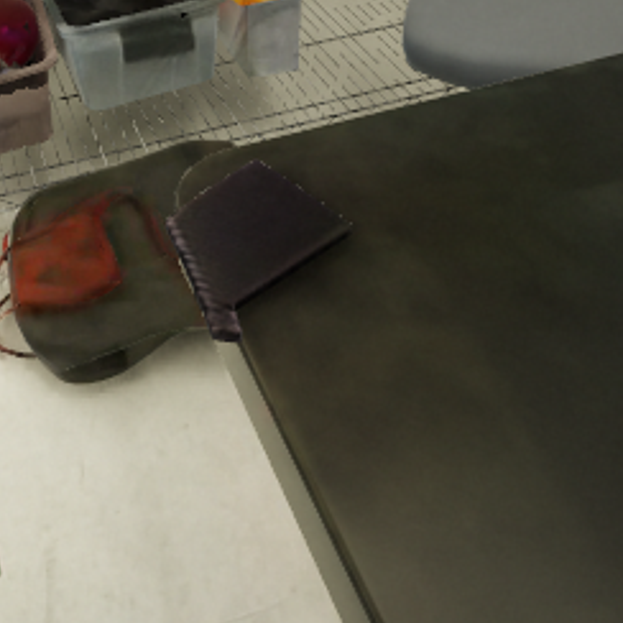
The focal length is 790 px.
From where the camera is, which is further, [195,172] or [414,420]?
[195,172]

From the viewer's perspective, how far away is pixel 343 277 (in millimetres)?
143

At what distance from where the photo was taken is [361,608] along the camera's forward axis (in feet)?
0.352

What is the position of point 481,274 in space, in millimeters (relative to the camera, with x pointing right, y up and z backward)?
(29, 7, -145)

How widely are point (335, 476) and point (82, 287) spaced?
91.6cm

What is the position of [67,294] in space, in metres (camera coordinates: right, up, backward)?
(-0.307, 0.019, -0.975)

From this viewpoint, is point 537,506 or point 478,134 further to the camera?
point 478,134

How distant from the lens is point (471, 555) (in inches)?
4.35

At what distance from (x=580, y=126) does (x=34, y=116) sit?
3.512 ft

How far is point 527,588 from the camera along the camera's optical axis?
10.8cm

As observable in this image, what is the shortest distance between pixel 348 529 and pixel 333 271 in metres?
0.048

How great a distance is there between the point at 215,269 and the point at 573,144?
0.270 ft

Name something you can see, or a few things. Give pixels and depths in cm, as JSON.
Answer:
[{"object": "backpack", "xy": [95, 238], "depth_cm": 103.9}]

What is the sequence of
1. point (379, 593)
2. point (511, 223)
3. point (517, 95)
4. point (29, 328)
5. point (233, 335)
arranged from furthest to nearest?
point (29, 328) → point (517, 95) → point (511, 223) → point (233, 335) → point (379, 593)

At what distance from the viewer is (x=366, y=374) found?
0.423 feet

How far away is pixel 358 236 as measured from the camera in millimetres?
150

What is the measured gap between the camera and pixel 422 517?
0.113 metres

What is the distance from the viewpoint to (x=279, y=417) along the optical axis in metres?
0.123
